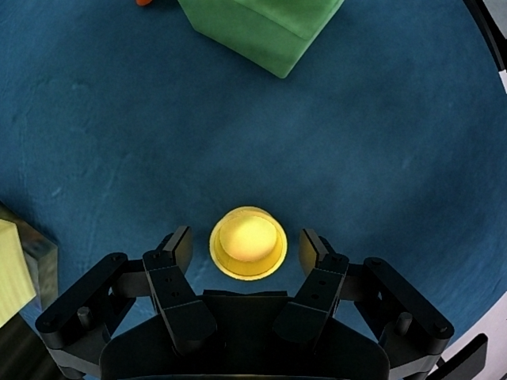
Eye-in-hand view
For the TCP to aim directly at pixel <37, 233>, the required in-plane correction is 7 inches to the left and 0 inches down.
With respect to the fingers, pixel <274, 237> is located on the right.
The camera is separated from the small yellow cup by 7 inches.
